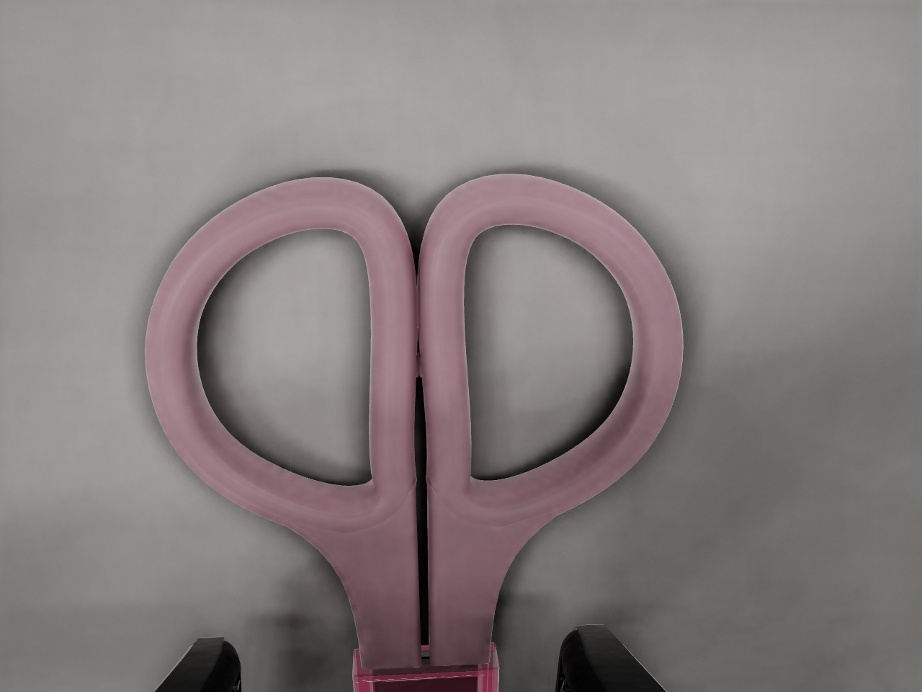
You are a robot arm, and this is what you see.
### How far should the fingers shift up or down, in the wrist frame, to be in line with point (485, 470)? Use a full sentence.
For the arm to point straight at point (485, 470), its up/down shift in the gripper's own frame is 0.9in up.

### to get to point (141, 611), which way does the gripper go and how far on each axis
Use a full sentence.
Getting the fingertips onto point (141, 611) requires moving 1.2in left, 0.2in up and 0.5in forward.

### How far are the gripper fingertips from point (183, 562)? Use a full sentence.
The distance separating point (183, 562) from the fingertips is 1.2in.

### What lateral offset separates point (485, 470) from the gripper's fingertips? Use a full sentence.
The lateral shift required before the jaws line up with point (485, 470) is 0.4in right.

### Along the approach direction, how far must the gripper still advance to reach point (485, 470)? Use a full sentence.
The approach depth from the fingertips to point (485, 470) is about 0.4in.

